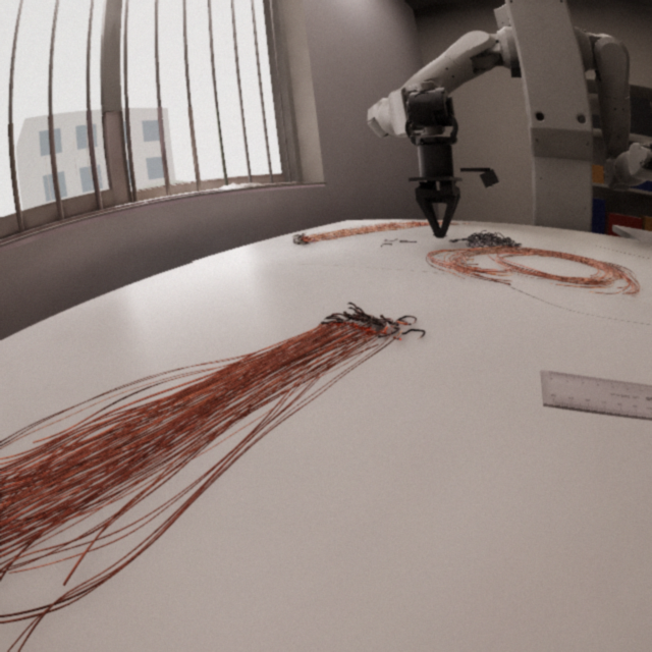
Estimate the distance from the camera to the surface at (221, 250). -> 103.1 centimetres
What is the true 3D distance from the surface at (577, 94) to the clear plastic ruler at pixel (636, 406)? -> 89.9 centimetres
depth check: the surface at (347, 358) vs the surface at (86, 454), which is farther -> The surface at (347, 358)
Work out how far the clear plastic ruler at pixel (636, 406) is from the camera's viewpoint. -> 11.2 centimetres
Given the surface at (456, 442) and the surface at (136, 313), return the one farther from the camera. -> The surface at (136, 313)
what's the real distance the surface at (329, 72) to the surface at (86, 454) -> 178.9 centimetres
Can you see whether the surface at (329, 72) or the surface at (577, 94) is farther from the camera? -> The surface at (329, 72)
